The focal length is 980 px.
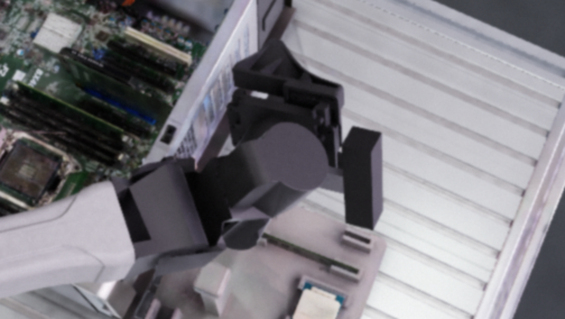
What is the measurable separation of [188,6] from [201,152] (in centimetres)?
17.0

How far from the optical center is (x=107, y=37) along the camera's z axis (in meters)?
1.153

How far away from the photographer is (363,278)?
3.556ft

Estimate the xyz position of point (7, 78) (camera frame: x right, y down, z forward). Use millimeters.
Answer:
(-316, -93, 1135)

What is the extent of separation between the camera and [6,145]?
3.622 ft

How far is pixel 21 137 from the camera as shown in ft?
3.644

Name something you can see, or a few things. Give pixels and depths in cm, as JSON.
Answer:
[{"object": "green memory stick", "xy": [321, 257], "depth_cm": 106.3}, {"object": "silver cpu", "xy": [313, 315], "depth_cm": 105.5}]

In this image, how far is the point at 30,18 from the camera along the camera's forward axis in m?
1.159

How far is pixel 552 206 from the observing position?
1.123 m

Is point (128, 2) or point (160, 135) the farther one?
point (128, 2)

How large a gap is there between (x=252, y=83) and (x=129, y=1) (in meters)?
0.331

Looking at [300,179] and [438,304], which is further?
[438,304]

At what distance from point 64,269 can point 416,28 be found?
24.83 inches

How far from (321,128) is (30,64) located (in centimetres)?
45.4

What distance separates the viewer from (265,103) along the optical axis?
2.738 ft

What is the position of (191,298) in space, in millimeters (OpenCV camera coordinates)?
(-99, 150, 1074)

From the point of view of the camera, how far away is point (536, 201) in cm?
113.7

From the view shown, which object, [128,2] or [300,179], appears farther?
[128,2]
